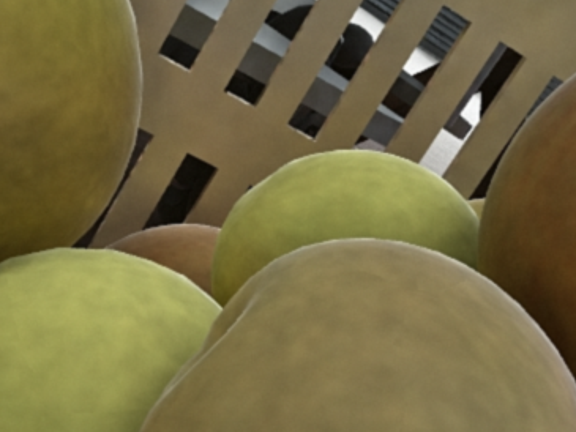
Check the photo: how much farther is the surface at (363, 81) than the surface at (92, 3) (inches)? Just the number.
Answer:
2.2
The surface at (482, 108) nearer to the lens than the surface at (51, 112)? Yes or no?
Answer:
No.
please estimate depth for the surface at (565, 385)
Measure in inches. Just the number.
Answer:
2.7
Please report the distance between the lens and the surface at (561, 297). Measure in inches. Just the number.
Answer:
3.1
What's the range from the camera to the surface at (168, 29) (inches)? Just the number.
Answer:
5.6
Give the 3D distance separating the surface at (482, 108) and the surface at (561, 297). Measure in inches. Just the number.
Answer:
20.8
